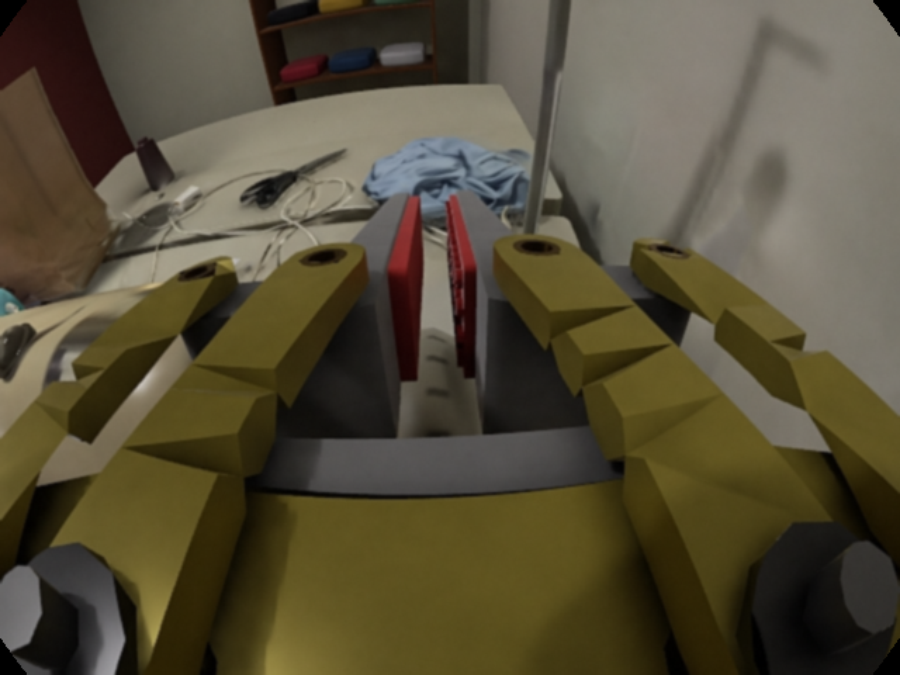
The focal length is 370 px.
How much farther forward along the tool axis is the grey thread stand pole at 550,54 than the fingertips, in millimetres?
About 213 millimetres along the axis.
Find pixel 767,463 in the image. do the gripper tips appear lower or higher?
The gripper tips are higher in the image.
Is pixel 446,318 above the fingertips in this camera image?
No.
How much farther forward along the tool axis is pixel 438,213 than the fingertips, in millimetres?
About 336 millimetres along the axis.
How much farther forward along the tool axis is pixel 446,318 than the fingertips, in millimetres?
About 218 millimetres along the axis.
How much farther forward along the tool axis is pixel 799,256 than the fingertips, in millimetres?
About 103 millimetres along the axis.
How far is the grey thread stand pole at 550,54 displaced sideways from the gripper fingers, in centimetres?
9.4 centimetres to the right or so.
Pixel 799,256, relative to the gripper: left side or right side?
For pixel 799,256, it's right.
